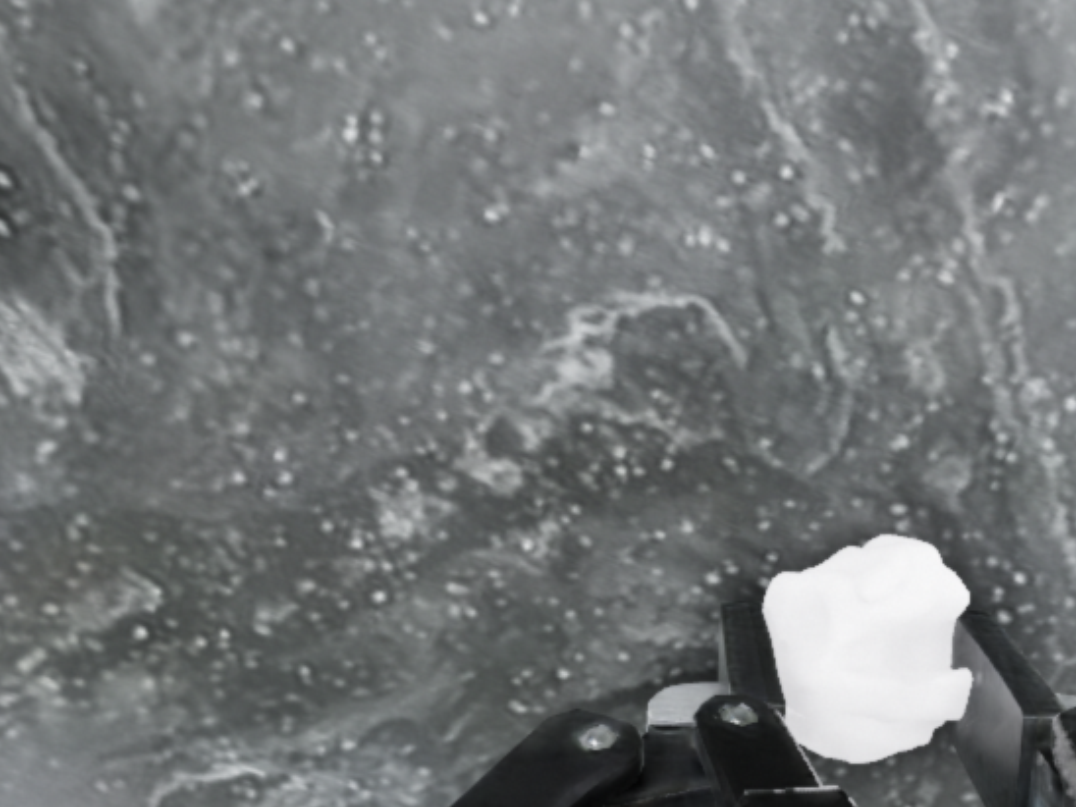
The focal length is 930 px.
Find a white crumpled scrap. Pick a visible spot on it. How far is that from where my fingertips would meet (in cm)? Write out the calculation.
Where the fingertips would meet: pixel (849, 652), depth ≈ 16.6 cm
White crumpled scrap: pixel (827, 641), depth ≈ 14.9 cm
Forward = object depth - fingertip depth = 14.9 - 16.6 = -1.7 cm
Right of the fingertips ≈ -0.7 cm
Down from the fingertips ≈ -0.6 cm
Total distance = sqrt(forward^2 + right^2 + down^2) = sqrt((-1.7)^2 + (-0.7)^2 + (-0.6)^2) = 1.9 cm
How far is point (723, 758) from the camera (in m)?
0.110
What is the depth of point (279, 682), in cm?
17.2
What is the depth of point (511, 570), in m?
0.164
